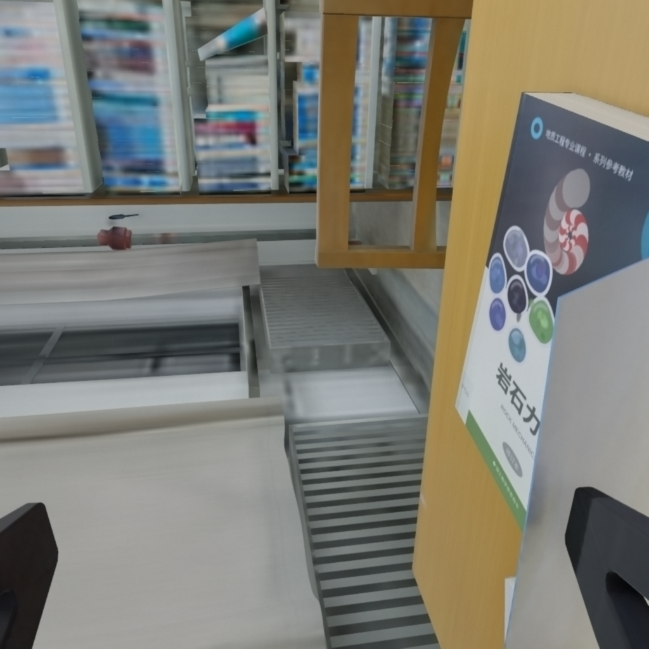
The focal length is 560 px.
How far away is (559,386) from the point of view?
0.096 meters

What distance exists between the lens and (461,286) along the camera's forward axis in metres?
0.558

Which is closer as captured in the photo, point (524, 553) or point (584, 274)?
point (524, 553)

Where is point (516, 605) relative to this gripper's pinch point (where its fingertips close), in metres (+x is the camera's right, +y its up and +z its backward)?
(0.041, -0.020, -0.007)

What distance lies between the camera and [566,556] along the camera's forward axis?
125 millimetres

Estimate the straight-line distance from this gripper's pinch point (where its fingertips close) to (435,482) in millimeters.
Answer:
592

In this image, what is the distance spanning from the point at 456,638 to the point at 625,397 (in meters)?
0.608

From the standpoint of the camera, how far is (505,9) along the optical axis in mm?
443

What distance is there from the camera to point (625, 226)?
0.874 ft

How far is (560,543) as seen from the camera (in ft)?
0.393

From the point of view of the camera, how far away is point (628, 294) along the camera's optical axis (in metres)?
0.105

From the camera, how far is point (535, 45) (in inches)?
15.84

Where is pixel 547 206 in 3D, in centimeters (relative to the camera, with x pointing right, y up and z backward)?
(13.1, 7.0, -33.2)

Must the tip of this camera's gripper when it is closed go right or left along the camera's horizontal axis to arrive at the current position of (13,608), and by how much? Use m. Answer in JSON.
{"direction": "left", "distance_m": 0.049}

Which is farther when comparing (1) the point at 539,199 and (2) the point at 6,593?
(1) the point at 539,199

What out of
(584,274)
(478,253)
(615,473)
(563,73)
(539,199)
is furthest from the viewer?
(478,253)

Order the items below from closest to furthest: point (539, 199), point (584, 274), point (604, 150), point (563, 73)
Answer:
point (604, 150) < point (584, 274) < point (539, 199) < point (563, 73)

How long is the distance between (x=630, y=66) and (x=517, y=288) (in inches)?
5.51

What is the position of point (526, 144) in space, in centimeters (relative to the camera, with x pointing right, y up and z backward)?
(12.6, 11.2, -35.1)

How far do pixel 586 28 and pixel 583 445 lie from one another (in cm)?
33.0

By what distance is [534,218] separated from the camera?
13.63 inches

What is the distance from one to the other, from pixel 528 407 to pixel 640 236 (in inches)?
5.72

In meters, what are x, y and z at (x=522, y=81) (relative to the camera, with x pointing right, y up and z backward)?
(0.149, 0.183, -0.423)

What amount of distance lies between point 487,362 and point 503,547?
186mm

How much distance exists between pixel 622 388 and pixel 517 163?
11.03 inches

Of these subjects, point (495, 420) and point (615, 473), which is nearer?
point (615, 473)

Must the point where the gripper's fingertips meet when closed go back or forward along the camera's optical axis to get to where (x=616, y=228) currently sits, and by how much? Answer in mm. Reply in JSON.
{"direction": "forward", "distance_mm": 165}
